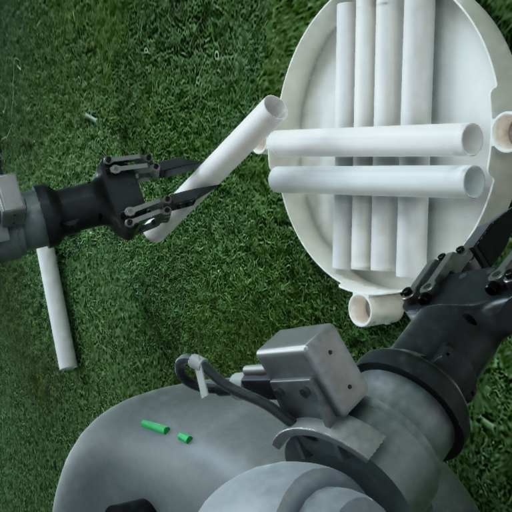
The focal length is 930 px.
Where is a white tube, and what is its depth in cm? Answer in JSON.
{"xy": [403, 145], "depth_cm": 86.4}
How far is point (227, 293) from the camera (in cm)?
121.1
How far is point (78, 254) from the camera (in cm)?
152.0
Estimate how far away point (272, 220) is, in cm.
112.9
